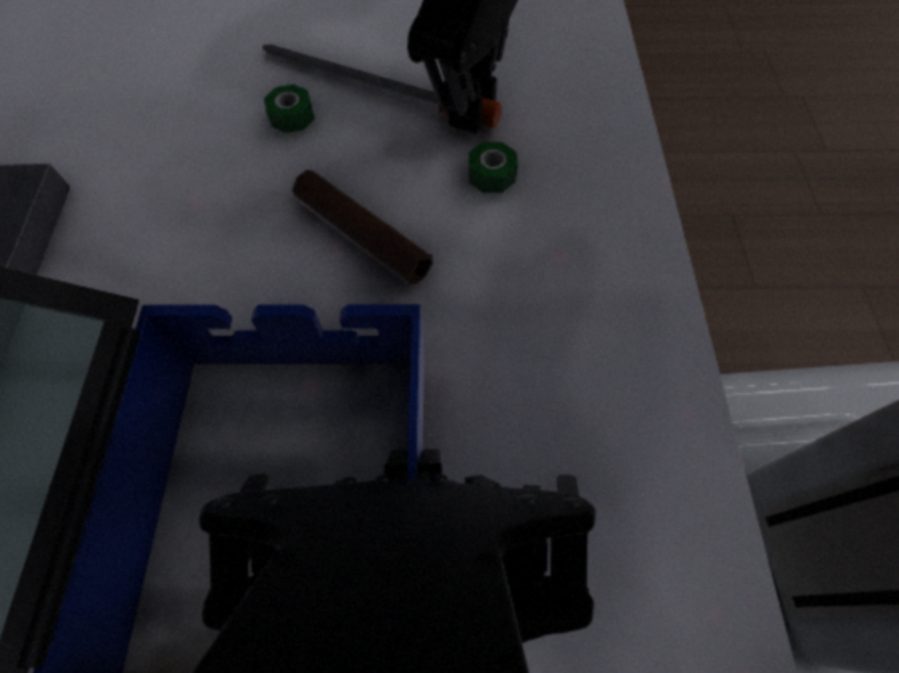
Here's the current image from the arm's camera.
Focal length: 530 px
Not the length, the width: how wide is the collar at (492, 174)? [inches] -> about 1.0 in
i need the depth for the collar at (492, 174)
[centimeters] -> about 28.1 cm
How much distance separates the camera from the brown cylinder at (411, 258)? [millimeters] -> about 251 mm
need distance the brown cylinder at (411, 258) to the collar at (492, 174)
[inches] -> about 2.8 in
